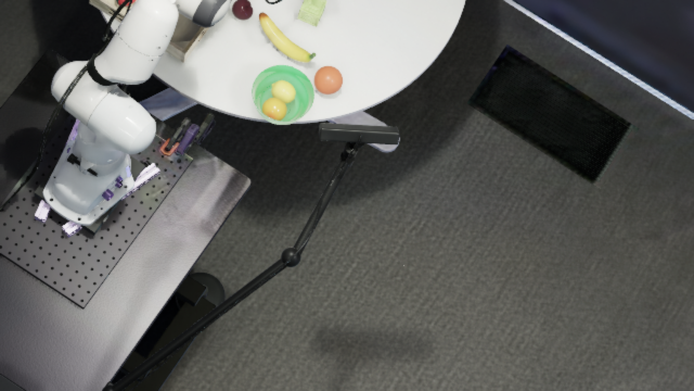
gripper aperture needed for the orange @ [333, 80]? 7 cm
Measure how far the orange @ [333, 80] and the yellow banana @ [280, 41] are from each other. 17 cm
Estimate depth: the yellow banana. 438 cm
